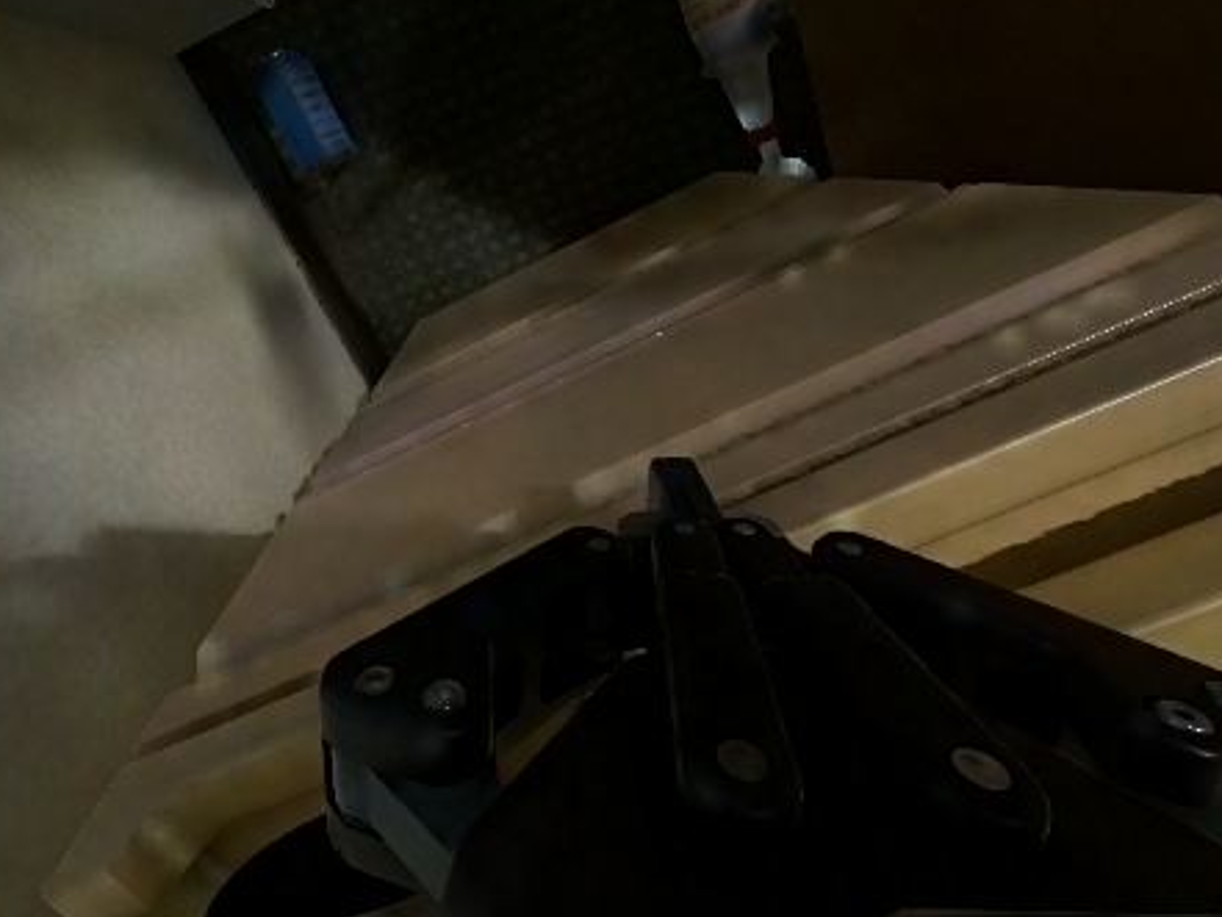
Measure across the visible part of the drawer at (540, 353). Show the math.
True span ≈ 38.6 cm
Edge pixels: (327, 454), (909, 180)
Apparent span = √((909 - 327)² + (454 - 180)²) = 643 px
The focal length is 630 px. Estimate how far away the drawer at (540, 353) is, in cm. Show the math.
Distance from the camera = focal length · true span / apparent span = 630 · 38.6 / 643 = 37.8 cm
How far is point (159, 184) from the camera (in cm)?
51.2
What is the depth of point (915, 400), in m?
0.17
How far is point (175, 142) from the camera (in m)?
0.56
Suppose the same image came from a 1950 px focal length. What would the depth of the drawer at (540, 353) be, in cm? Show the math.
Distance from the camera = focal length · true span / apparent span = 1950 · 38.6 / 643 = 117.1 cm
